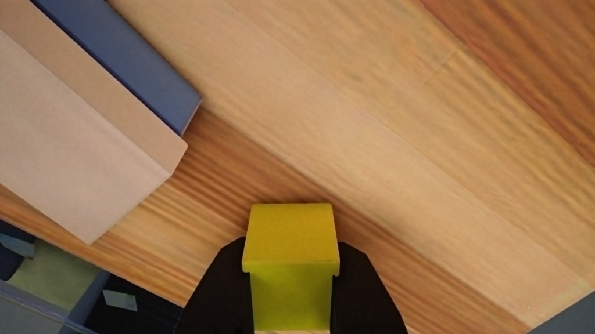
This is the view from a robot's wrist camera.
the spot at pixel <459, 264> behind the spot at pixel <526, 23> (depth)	4.3 cm.
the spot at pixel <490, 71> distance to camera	12.1 cm.
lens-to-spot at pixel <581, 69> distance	12.1 cm.
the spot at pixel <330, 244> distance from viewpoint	12.3 cm.
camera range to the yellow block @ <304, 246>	12.2 cm.
